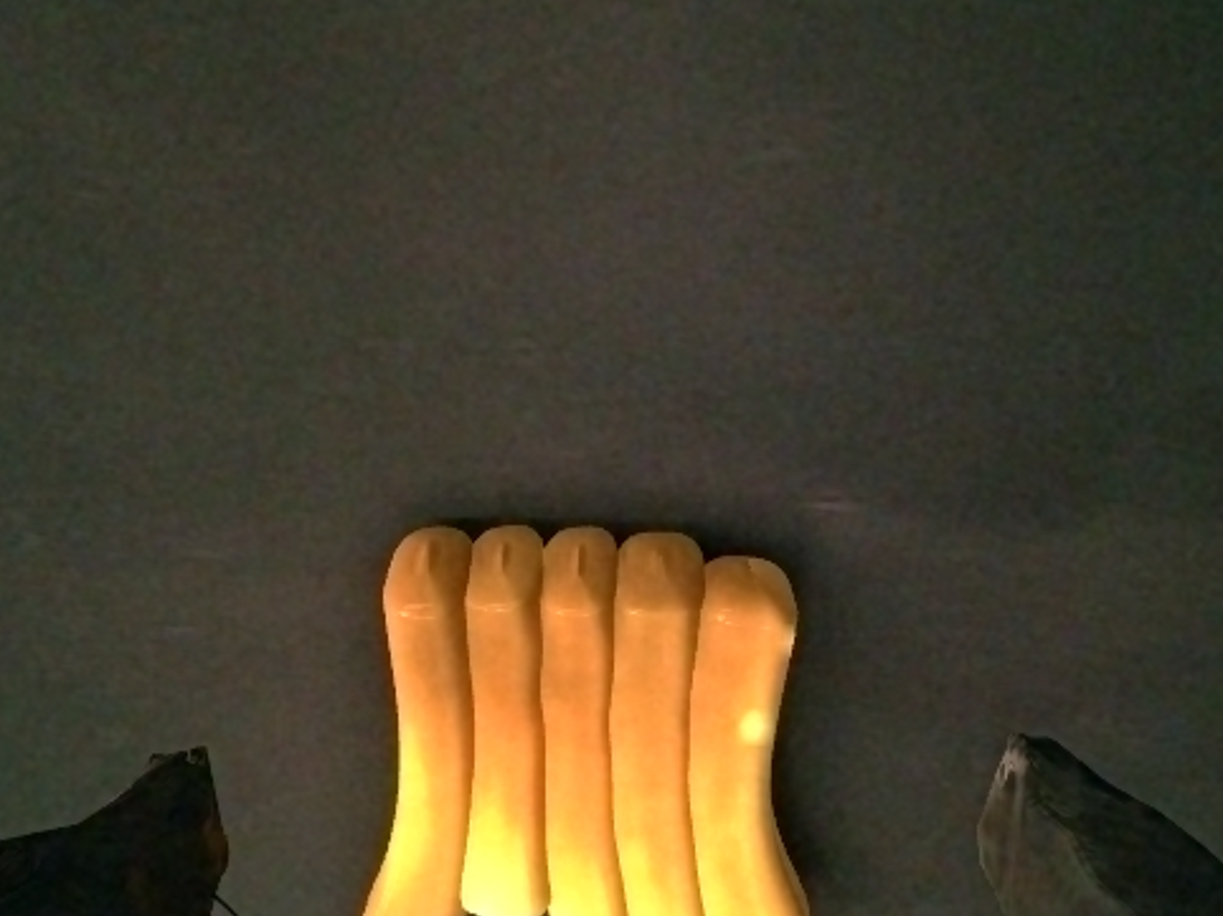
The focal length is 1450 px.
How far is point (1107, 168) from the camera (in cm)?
13.2
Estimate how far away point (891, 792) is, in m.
0.18
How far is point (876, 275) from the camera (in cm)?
13.9
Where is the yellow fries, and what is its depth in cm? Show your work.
Position in the image: (607, 701)
Edge pixels: (400, 754), (770, 754)
Size in the image = 770 - 400 = 370 px
True size ~ 4.0 cm
Depth = focal length * true size / size in the image = 1450 * 4.0 / 370 = 15.7 cm
